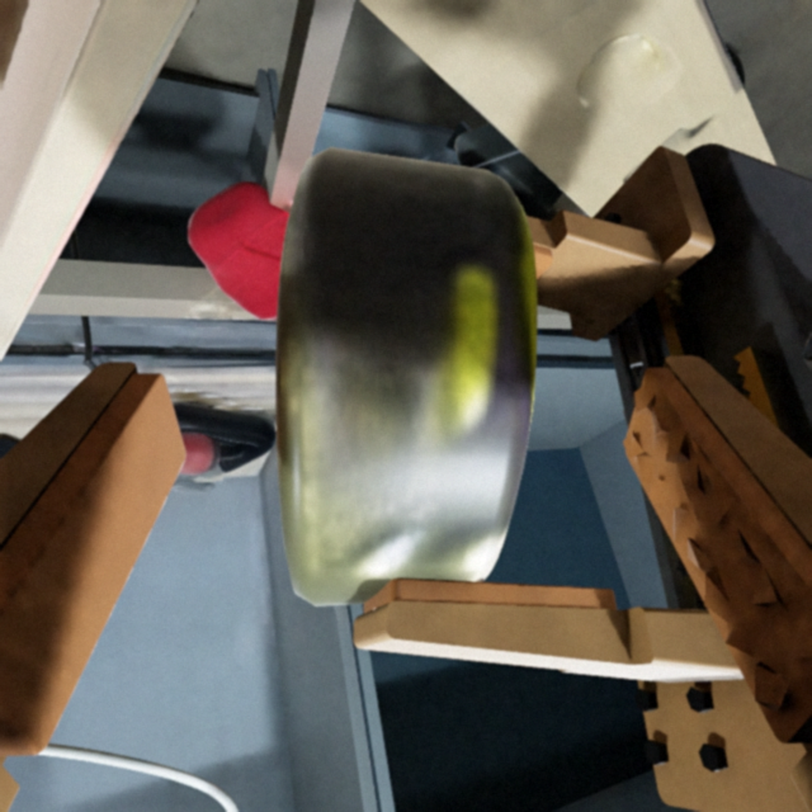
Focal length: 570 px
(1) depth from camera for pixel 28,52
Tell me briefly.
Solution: Roughly 204 millimeters.
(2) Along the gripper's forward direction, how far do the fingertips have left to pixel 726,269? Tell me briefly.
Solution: Estimated 58 millimeters.
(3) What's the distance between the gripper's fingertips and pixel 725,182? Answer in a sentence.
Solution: The gap is 101 millimeters.
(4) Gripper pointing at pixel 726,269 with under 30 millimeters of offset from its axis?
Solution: Nope.
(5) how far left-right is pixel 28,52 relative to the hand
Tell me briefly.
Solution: Around 133 millimeters to the left.
